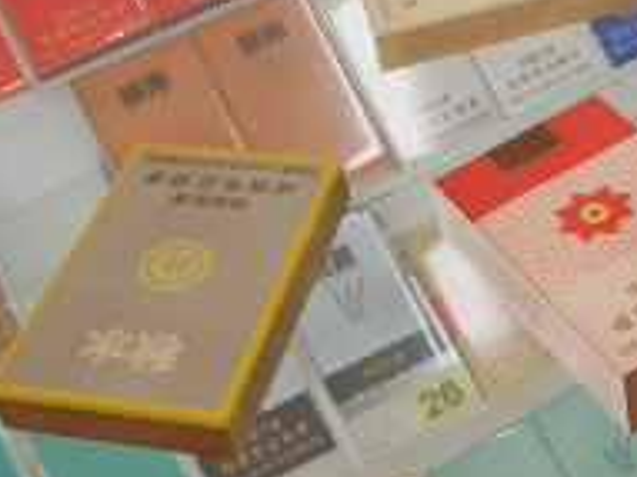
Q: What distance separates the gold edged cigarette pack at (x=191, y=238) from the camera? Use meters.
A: The distance between the lens and the gold edged cigarette pack at (x=191, y=238) is 0.390 m.
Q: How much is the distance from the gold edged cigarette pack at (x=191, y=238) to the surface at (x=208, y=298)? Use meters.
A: A straight line from the gold edged cigarette pack at (x=191, y=238) to the surface at (x=208, y=298) would be 0.024 m long.
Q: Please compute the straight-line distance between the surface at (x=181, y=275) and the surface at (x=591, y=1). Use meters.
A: Taking depth into account, the surface at (x=181, y=275) and the surface at (x=591, y=1) are 0.155 m apart.
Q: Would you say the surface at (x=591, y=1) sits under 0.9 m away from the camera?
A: yes
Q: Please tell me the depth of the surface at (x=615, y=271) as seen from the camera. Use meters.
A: The camera sees the surface at (x=615, y=271) at a depth of 0.340 m.
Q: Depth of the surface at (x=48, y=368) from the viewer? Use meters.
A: The surface at (x=48, y=368) lies at roughly 0.367 m from the camera.
